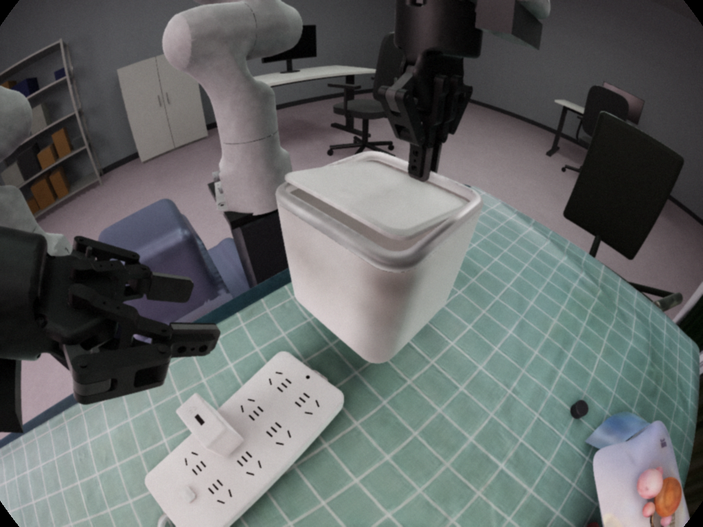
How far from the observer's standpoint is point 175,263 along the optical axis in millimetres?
475

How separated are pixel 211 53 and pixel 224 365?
42.1cm

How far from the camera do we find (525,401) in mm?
277

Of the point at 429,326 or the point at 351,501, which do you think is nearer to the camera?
the point at 351,501

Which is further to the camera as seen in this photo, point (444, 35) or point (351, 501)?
point (351, 501)

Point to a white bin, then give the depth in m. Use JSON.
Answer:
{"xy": [395, 310], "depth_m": 0.213}

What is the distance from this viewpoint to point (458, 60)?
207 mm

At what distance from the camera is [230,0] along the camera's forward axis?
319 mm

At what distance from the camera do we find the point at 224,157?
475mm

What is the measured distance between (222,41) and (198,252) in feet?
1.238

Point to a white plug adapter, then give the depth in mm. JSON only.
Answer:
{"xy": [221, 441], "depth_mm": 197}

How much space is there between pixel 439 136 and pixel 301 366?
27.1 centimetres

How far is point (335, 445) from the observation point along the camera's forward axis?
254 millimetres

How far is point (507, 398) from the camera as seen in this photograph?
0.928 feet

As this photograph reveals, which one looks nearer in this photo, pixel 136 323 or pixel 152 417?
pixel 136 323

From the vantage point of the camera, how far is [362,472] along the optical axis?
23.4cm

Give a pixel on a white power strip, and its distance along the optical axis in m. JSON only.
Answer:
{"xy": [218, 484], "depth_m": 0.195}

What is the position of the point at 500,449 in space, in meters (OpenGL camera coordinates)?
(0.159, -0.198, -0.240)

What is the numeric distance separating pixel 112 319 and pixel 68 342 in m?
0.031

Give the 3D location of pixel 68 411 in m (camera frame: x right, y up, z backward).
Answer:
(-0.389, -0.204, -0.229)
